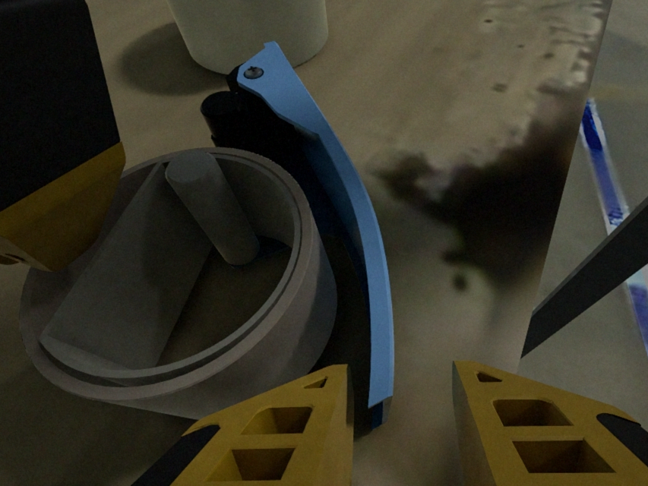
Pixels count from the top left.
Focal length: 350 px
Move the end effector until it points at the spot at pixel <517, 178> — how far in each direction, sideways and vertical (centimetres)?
right: 6.4 cm / up: 2.2 cm

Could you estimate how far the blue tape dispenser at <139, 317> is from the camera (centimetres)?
11.7 cm

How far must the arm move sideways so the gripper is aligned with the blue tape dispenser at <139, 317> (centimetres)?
left: 8.6 cm

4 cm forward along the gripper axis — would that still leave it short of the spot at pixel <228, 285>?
yes

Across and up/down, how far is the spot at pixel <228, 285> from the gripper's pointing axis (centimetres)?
left: 7.3 cm / down: 1.2 cm

